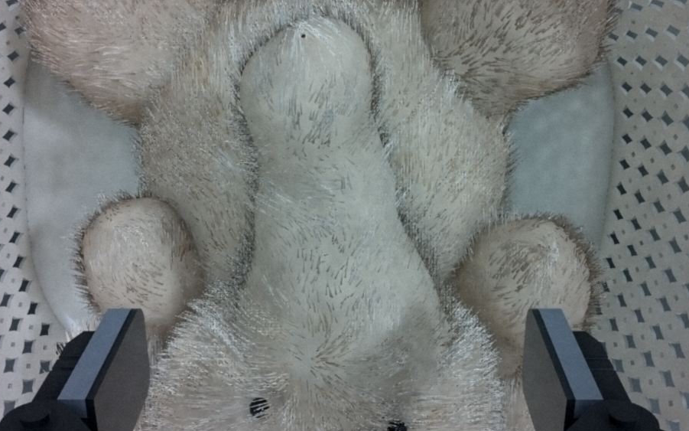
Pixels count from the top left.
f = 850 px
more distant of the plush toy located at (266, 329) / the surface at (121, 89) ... the surface at (121, 89)
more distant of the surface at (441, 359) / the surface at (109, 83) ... the surface at (109, 83)
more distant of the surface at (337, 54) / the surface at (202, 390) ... the surface at (202, 390)
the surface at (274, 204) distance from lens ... 204 mm
